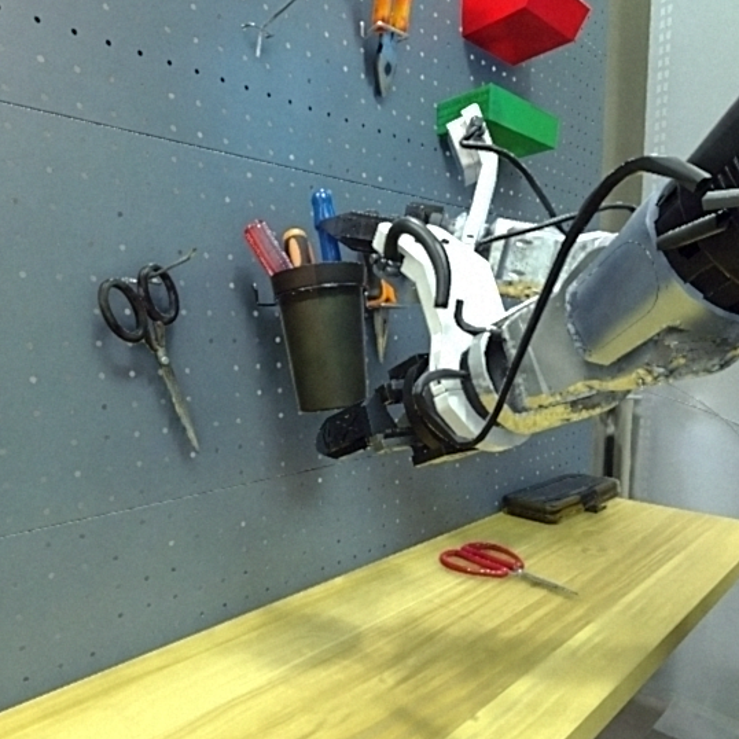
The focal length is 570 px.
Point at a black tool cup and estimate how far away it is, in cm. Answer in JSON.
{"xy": [334, 363], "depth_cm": 47.8}
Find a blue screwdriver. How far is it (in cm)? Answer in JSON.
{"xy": [317, 198], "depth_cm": 49.3}
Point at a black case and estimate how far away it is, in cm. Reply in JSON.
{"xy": [541, 500], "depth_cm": 82.4}
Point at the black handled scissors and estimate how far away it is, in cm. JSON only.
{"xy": [149, 308], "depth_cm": 44.5}
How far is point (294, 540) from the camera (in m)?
0.601
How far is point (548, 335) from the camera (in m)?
0.238
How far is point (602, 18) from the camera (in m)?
0.951
